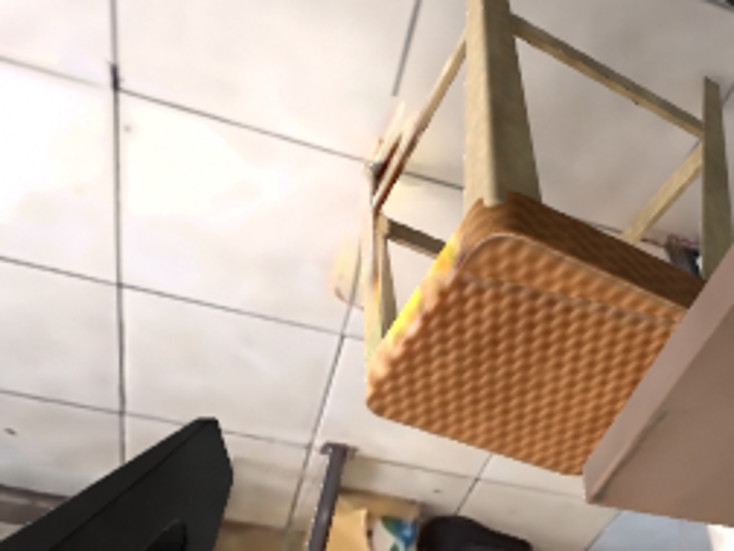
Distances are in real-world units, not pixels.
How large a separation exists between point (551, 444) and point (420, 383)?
0.165m

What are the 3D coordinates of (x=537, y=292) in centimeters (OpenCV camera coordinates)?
(14.4, 1.5, 52.1)

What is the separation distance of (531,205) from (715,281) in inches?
13.44

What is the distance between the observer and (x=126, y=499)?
90mm

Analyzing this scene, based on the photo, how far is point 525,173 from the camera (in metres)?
0.532

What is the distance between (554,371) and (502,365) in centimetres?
5.0

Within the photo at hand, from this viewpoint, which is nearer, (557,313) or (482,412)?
(557,313)

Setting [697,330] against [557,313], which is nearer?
[697,330]

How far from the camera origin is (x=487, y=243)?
1.614 feet

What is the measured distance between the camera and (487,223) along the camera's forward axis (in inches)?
19.44

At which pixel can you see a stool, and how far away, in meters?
(487,360), 0.588 meters

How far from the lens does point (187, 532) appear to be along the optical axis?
0.104m

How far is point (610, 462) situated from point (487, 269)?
0.296 m

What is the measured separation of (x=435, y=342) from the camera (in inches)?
22.82

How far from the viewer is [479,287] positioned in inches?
20.69

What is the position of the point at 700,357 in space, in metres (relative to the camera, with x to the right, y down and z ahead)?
(0.099, 0.025, 0.177)

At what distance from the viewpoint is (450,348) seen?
58.3cm

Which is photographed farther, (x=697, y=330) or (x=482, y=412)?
(x=482, y=412)
